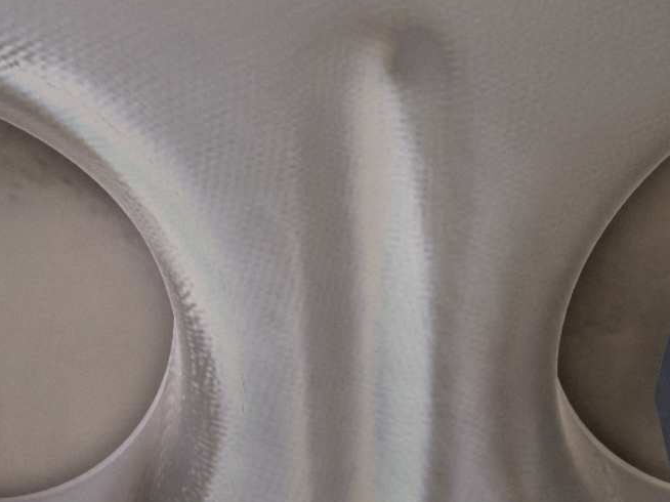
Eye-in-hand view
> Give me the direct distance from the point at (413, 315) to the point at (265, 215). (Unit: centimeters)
2.2 centimeters.
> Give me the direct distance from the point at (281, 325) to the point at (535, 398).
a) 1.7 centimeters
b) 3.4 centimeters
b) 3.4 centimeters
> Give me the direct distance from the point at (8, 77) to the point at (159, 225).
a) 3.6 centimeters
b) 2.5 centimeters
b) 2.5 centimeters
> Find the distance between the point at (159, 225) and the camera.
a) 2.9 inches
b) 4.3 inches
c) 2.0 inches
b) 4.3 inches
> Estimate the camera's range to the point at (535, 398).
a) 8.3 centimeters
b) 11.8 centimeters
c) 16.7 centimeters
b) 11.8 centimeters
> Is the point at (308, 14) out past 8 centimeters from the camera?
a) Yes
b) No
a) Yes
